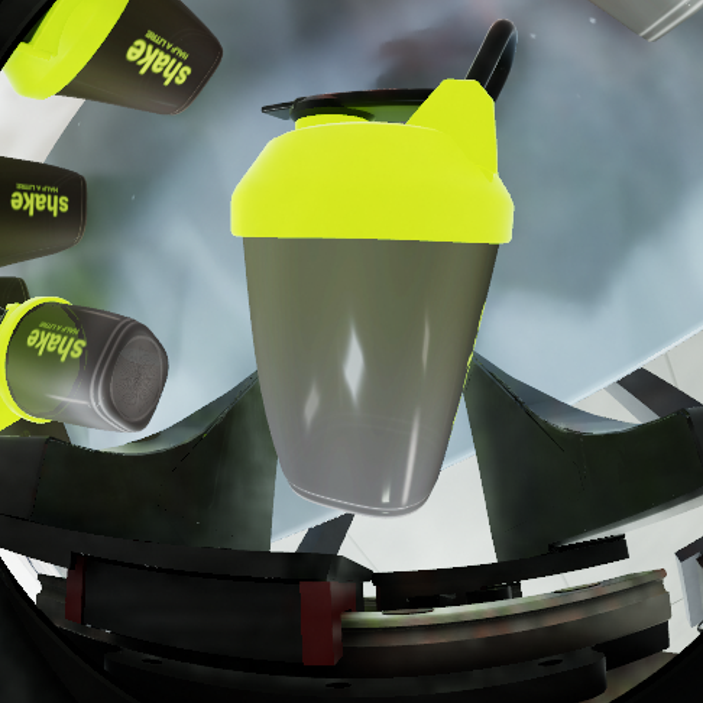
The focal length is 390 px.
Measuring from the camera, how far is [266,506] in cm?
12.3

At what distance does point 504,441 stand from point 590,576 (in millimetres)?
1471

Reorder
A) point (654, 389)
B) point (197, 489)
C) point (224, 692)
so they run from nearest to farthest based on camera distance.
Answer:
point (224, 692) < point (197, 489) < point (654, 389)

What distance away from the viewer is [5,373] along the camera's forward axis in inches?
7.10

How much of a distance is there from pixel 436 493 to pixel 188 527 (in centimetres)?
118.4

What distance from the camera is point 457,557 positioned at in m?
1.171

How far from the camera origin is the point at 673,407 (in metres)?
0.348

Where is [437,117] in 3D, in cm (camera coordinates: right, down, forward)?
(1.9, -5.9, 8.4)

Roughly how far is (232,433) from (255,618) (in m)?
0.077

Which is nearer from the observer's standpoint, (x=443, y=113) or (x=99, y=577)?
(x=99, y=577)

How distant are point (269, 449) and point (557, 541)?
9.7 cm

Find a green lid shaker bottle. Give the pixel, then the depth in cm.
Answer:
(142, 45), 13.0 cm

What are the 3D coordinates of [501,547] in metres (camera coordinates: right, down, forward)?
(0.046, 0.061, 0.104)

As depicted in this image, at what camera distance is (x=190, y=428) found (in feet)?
0.289

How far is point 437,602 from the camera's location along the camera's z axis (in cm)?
8.8

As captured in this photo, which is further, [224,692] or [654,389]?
[654,389]

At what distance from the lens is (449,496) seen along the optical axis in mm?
1133

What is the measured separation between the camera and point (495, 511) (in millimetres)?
109
